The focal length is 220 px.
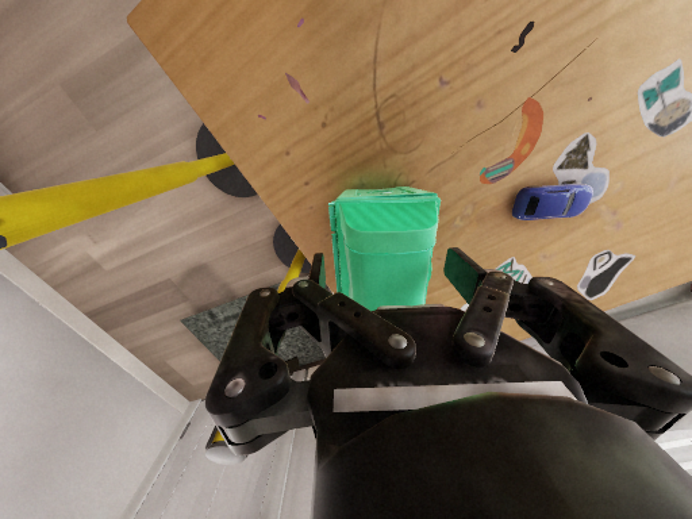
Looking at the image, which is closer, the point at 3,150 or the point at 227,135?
the point at 227,135

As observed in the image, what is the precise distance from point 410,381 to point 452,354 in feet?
0.059

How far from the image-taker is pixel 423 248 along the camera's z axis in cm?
14.3

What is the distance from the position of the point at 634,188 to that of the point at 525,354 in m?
0.293

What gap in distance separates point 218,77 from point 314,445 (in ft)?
5.192

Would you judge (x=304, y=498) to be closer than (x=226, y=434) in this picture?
No

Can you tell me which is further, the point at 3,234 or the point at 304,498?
the point at 304,498

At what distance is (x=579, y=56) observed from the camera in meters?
0.175

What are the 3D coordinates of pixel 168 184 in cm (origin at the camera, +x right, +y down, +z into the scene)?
(-45.6, -19.2, 56.6)

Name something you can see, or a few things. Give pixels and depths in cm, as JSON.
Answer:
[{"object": "blue car", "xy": [580, 195], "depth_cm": 20.8}]

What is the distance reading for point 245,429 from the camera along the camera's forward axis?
65 millimetres

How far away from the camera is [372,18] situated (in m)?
0.165

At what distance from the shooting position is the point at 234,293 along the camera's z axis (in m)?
1.385

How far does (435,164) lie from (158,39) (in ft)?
0.809

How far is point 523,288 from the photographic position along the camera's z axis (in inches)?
4.30

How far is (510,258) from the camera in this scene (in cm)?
25.7

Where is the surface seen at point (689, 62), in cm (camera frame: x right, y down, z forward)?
(27.5, -15.7, 17.7)

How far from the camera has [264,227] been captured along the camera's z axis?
46.87 inches
